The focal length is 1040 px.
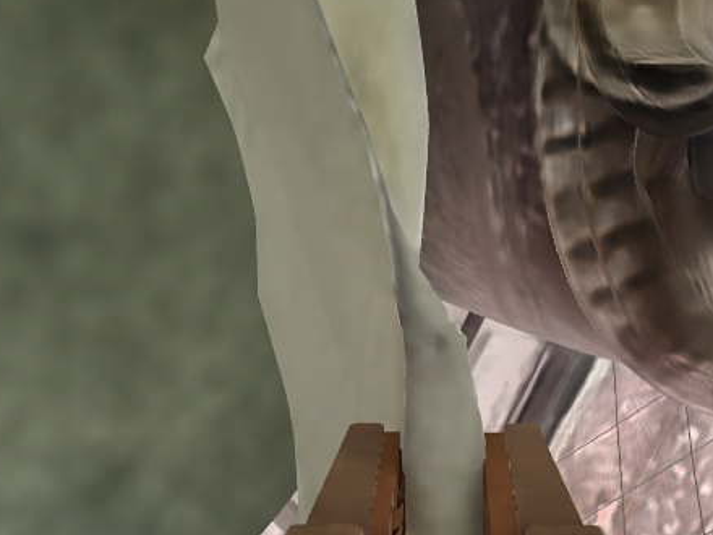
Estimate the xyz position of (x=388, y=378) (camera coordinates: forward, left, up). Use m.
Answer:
(0.159, -0.005, -0.017)

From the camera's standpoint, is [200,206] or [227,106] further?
[200,206]

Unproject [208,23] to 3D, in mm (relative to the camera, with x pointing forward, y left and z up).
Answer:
(379, 53, 88)

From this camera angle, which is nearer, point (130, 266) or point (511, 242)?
point (130, 266)

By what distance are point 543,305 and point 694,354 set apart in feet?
0.313

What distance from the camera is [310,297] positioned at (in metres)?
0.214

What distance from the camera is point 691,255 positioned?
0.564 m

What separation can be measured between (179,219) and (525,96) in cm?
22.0

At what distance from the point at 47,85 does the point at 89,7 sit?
0.030m

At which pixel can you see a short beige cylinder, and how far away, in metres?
(674,10), 0.450 metres

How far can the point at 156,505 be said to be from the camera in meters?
0.405

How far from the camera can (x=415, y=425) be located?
122mm

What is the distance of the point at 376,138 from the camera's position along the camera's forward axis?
37.9cm

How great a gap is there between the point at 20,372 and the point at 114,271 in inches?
1.80

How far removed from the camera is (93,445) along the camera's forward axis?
38.6 centimetres

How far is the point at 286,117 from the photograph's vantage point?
191 millimetres

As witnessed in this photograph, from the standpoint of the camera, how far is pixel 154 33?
36.9 cm
